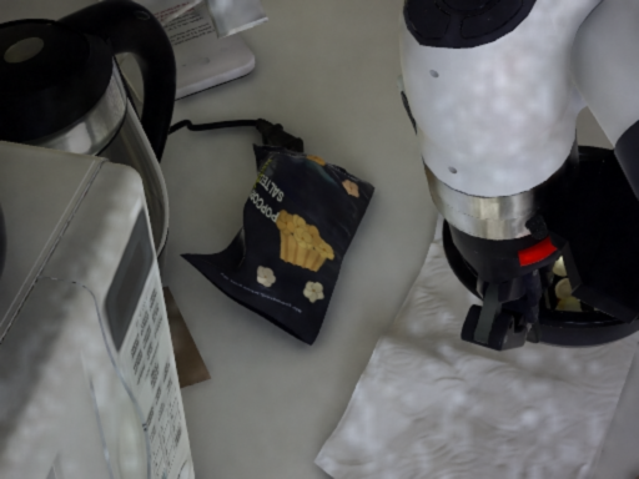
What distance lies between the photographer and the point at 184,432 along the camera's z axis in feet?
3.688

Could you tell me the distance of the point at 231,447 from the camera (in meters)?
1.212

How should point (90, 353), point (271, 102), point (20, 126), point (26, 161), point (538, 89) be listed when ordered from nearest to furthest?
point (538, 89) → point (90, 353) → point (26, 161) → point (20, 126) → point (271, 102)

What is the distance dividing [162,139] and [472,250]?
0.422m

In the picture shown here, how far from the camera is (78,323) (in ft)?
2.932

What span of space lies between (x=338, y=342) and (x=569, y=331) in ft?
0.688

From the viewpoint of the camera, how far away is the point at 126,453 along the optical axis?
101.0 centimetres

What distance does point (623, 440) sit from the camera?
1194 millimetres

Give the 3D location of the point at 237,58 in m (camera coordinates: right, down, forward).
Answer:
(-0.073, -0.163, 1.511)

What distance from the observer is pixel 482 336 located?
1029 mm

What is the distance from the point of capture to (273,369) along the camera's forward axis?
4.139ft

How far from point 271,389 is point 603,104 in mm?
465

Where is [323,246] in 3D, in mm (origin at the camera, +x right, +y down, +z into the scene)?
(3, 5, 1316)

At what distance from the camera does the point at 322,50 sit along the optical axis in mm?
1531

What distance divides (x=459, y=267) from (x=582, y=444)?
0.528ft

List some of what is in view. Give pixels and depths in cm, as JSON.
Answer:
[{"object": "black popcorn bag", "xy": [272, 240], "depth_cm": 128.0}, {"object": "black power cord", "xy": [280, 139], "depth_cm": 142.0}]

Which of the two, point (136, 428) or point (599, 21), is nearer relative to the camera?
point (599, 21)

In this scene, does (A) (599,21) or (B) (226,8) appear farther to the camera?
(B) (226,8)
